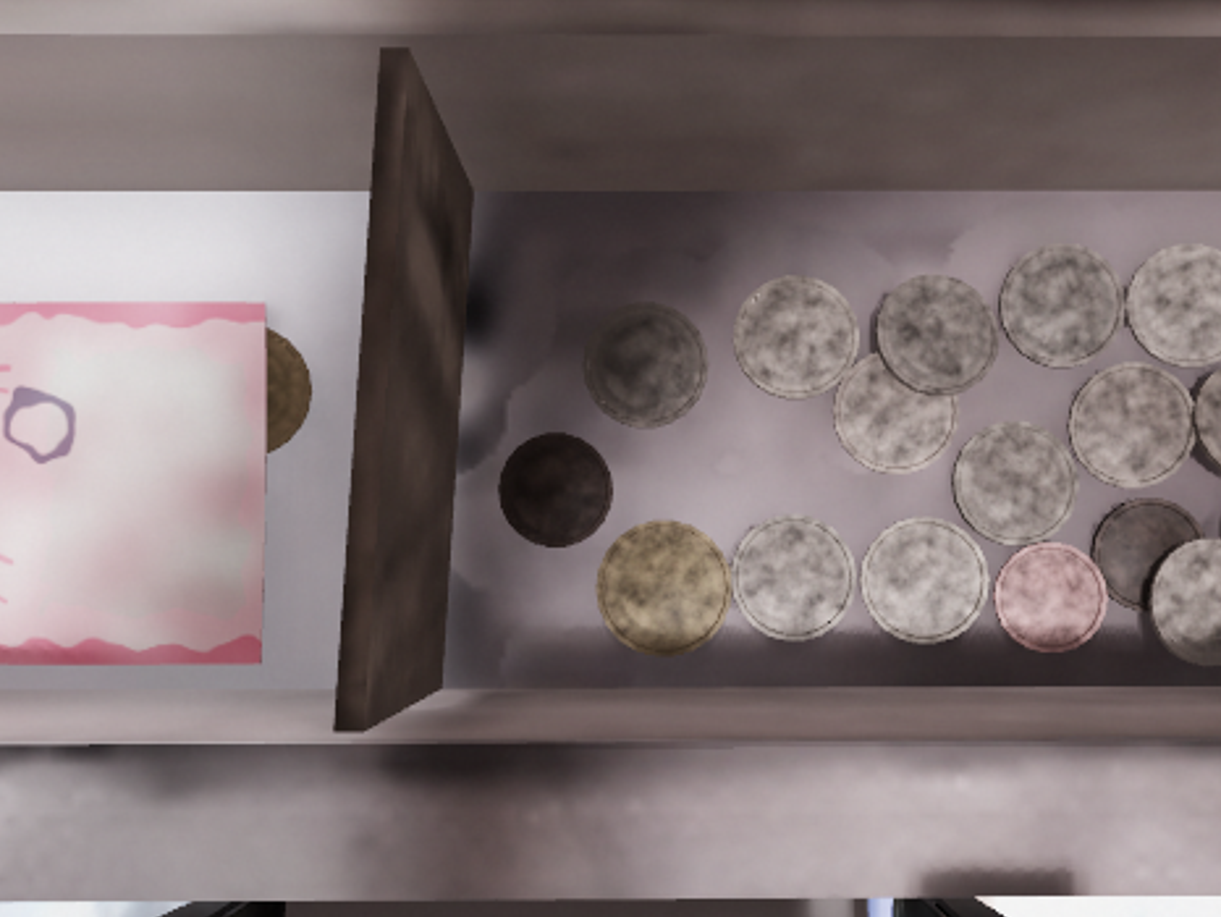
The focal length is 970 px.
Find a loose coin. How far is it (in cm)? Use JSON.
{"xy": [1180, 294], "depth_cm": 18.2}
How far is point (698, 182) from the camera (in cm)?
18.0
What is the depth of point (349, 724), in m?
0.13
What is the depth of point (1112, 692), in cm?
17.2
